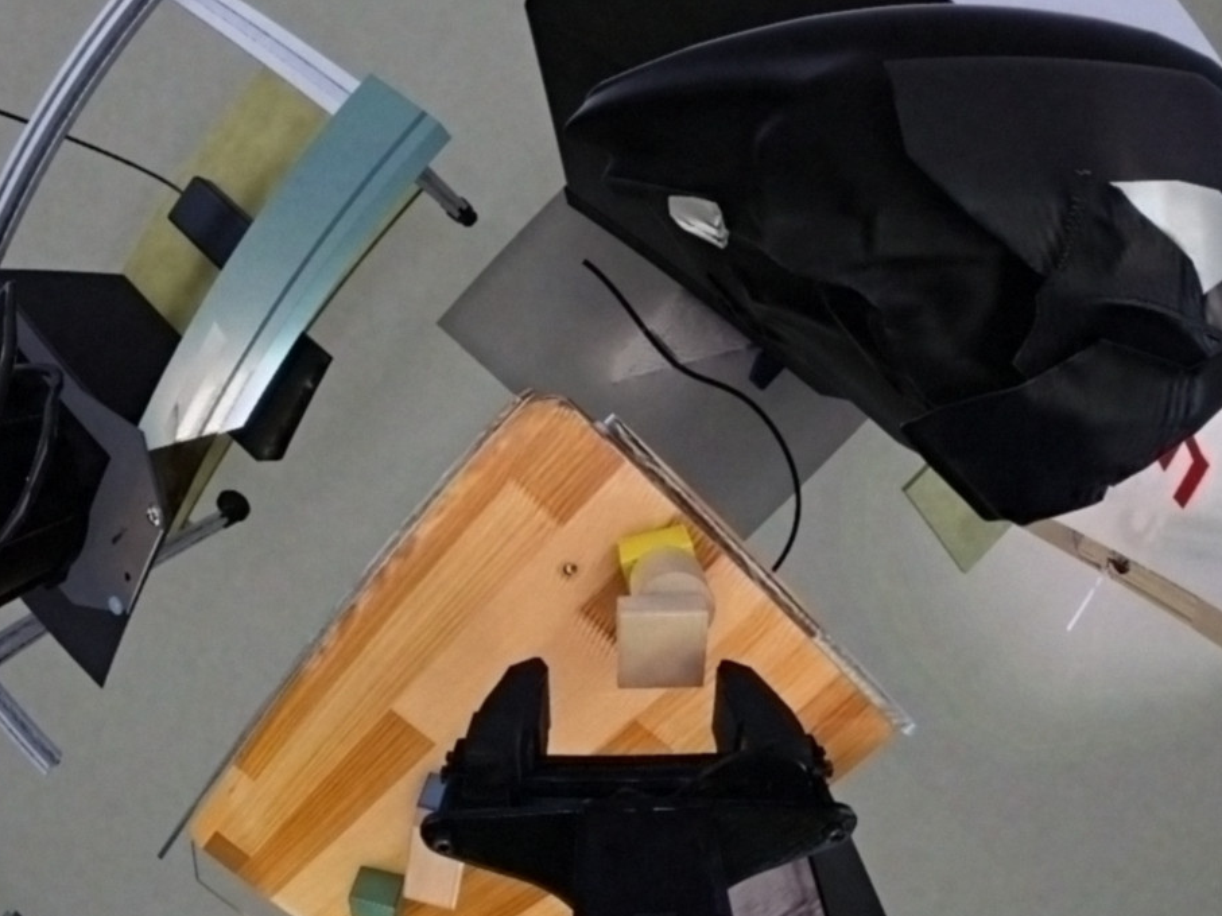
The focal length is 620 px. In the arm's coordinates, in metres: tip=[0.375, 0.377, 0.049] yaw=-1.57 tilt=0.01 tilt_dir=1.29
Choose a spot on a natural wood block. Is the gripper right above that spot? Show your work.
Natural wood block: pixel (677, 636)
Going straight down, the gripper lands at: (629, 670)
Offset right in the image ≈ 0.015 m
Offset up in the image ≈ 0.013 m
Image right, in the arm's axes = (cos(yaw), sin(yaw)) = (cos(-1.57), sin(-1.57)) = (0.001, -1.000)
Image up, in the arm's axes = (-sin(yaw), cos(yaw)) = (1.000, 0.001)
Move = offset right × image right + offset up × image up = 0.015 × (0.001, -1.000) + 0.013 × (1.000, 0.001) = (0.013, -0.015) m
Target = tip + move = (0.375, 0.377) + (0.013, -0.015) = (0.388, 0.362) m
Distance to move = √(0.013² + (-0.015)²) = 0.01985 m
Lined up (within 0.02 m)? 0.01985 < 0.02, so yes
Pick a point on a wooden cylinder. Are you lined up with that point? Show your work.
Wooden cylinder: pixel (683, 573)
Going straight down, the gripper lands at: (629, 670)
Offset right in the image ≈ 0.019 m
Offset up in the image ≈ 0.029 m
Image right, in the arm's axes = (cos(yaw), sin(yaw)) = (cos(-1.57), sin(-1.57)) = (0.001, -1.000)
Image up, in the arm's axes = (-sin(yaw), cos(yaw)) = (1.000, 0.001)
Move = offset right × image right + offset up × image up = 0.019 × (0.001, -1.000) + 0.029 × (1.000, 0.001) = (0.029, -0.019) m
Target = tip + move = (0.375, 0.377) + (0.029, -0.019) = (0.404, 0.358) m
Distance to move = √(0.029² + (-0.019)²) = 0.035 m
Lined up (within 0.02 m)? 0.035 ≥ 0.02, so no
